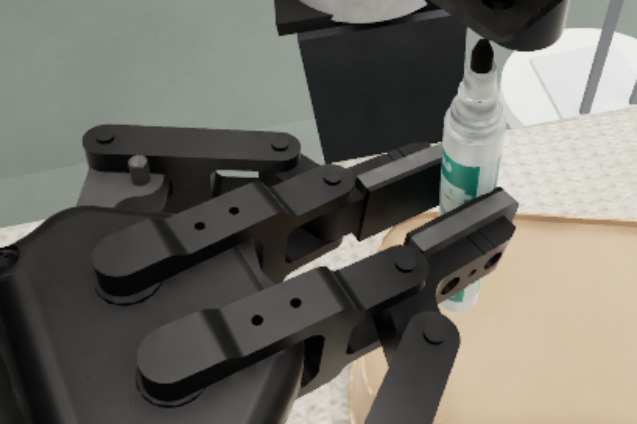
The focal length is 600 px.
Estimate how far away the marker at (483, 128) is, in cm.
14.3
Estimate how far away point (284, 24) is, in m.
0.483
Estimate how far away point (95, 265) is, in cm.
12.5
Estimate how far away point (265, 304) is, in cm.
12.6
